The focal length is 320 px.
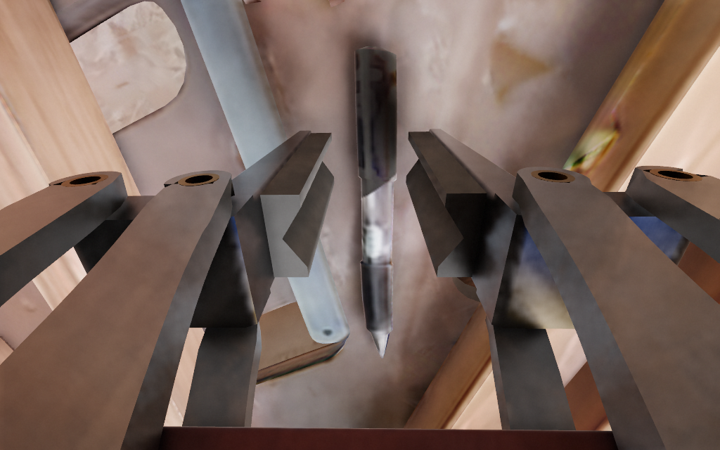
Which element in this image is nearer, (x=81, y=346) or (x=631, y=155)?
(x=81, y=346)

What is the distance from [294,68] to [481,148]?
0.082m

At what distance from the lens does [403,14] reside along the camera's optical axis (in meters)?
0.115

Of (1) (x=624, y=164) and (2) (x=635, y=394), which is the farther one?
(1) (x=624, y=164)

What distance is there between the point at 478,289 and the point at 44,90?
0.495 ft

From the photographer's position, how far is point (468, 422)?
149mm

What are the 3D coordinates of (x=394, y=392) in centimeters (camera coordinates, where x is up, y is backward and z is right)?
(-9.8, -18.5, 2.0)

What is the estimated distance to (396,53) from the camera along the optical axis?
120 mm

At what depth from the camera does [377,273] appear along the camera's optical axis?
0.142m

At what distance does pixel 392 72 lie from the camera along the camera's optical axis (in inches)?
4.48

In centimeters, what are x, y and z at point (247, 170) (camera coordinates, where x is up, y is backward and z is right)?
(1.2, -7.1, -2.5)

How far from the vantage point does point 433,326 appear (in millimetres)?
166

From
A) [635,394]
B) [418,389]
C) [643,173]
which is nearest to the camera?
[635,394]

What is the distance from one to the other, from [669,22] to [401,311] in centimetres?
15.1

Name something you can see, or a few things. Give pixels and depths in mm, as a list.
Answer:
- pen (370,60): 111 mm

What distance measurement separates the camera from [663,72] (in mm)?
103

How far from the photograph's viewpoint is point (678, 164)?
103 millimetres

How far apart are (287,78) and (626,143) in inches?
4.89
